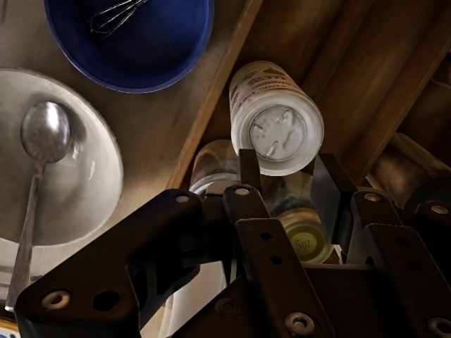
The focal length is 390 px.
Input: aligned with the white shaker can at x=294, y=143 within 3 centimetres?
Output: Yes
Input: What distance lies between the whisk at x=117, y=27 and the tips of the gripper? Use centimeters.
Output: 17.8 centimetres
Input: From the fingertips, how far forward (along the gripper axis) is the white shaker can at x=294, y=143? Use centimeters.
Output: 4.5 centimetres
Input: Estimate how much forward motion is left before the fingertips come level with the spoon at x=39, y=122. Use centimeters.
Output: 14.7 centimetres
Input: Is the spot at x=247, y=8 still farther away than 18 centimetres along the line the tool tip is pointing?
Output: No
Input: From the hand camera, give the spot at x=23, y=5's vertical offset from the gripper centerline. Use centimeters.
Output: 6.2 centimetres up
